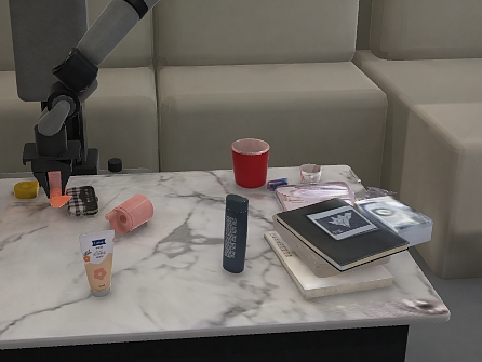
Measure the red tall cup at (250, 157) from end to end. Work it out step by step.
True size ≈ 11.0 cm
Edges: (250, 138), (250, 188)
Size in pixels = 188 - 138 = 50 px
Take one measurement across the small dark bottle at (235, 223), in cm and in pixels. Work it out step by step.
True size ≈ 13.3 cm
Edges: (233, 273), (237, 194)
Size in pixels = √((237 - 233)² + (273 - 194)²) = 79 px
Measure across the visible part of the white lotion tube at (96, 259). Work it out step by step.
True size ≈ 9.4 cm
Edges: (96, 232), (96, 290)
Size in pixels = 290 - 232 = 58 px
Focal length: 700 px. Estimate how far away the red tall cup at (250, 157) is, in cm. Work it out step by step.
Distance from the camera = focal length · true size / size in pixels = 700 · 11.0 / 50 = 154.0 cm
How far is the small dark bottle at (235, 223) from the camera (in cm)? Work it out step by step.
Distance from the camera = focal length · true size / size in pixels = 700 · 13.3 / 79 = 117.8 cm
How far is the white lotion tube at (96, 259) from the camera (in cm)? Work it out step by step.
Distance from the camera = focal length · true size / size in pixels = 700 · 9.4 / 58 = 113.4 cm
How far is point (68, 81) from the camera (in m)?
1.215
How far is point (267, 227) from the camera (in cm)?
130.8
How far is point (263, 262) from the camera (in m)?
1.196
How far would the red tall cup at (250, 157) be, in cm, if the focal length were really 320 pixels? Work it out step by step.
Distance from the camera = focal length · true size / size in pixels = 320 · 11.0 / 50 = 70.4 cm
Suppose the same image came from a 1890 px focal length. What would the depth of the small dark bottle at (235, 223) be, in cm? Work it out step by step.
Distance from the camera = focal length · true size / size in pixels = 1890 · 13.3 / 79 = 318.2 cm
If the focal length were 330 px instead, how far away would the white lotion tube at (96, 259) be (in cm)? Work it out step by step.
Distance from the camera = focal length · true size / size in pixels = 330 · 9.4 / 58 = 53.5 cm
